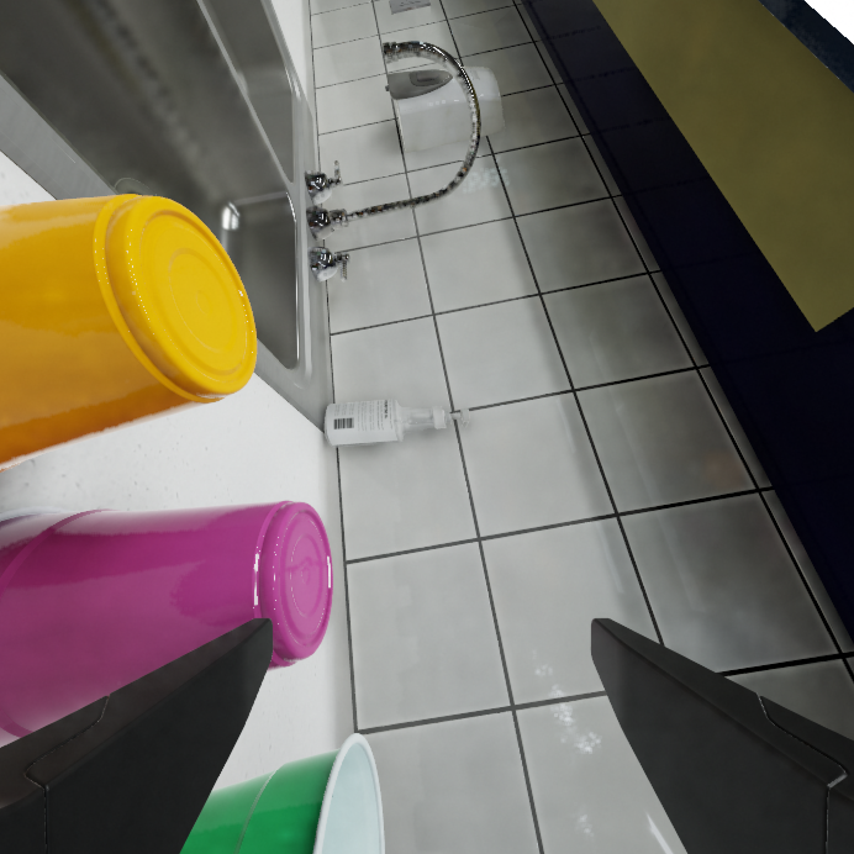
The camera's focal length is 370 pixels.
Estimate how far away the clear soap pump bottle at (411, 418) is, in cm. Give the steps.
Actual size ~ 21.8 cm
Endpoints: (324, 426), (469, 414)
Size in pixels = sqrt((469 - 324)**2 + (426 - 414)**2) = 145 px
Depth = focal length * actual size / size in pixels = 370 * 21.8 / 145 = 55.6 cm
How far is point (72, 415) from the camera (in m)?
0.10
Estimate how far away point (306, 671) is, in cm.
37.6
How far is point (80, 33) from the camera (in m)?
0.40
